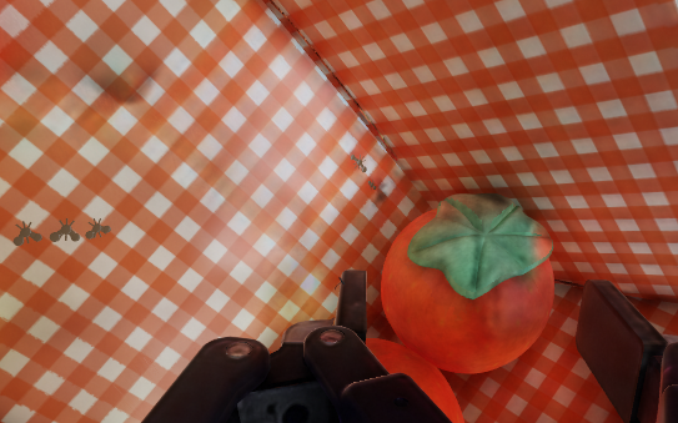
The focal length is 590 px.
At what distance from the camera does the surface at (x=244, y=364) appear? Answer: 0.111m
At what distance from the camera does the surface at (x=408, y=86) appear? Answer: 0.161m
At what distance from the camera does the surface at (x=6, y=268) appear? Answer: 0.144m
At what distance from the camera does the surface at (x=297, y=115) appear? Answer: 0.174m
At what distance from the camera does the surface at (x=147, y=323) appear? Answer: 0.163m
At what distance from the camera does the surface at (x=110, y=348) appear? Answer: 0.159m
